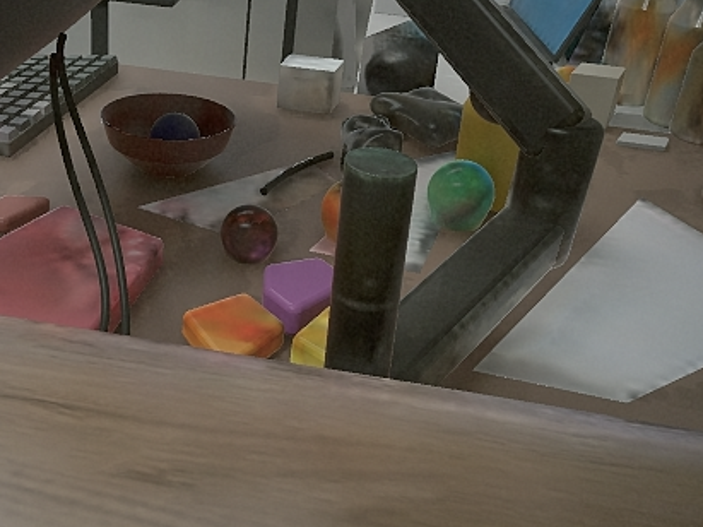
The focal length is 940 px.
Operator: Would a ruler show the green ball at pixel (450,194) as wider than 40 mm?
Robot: Yep
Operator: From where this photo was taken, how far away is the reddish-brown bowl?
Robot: 921 mm
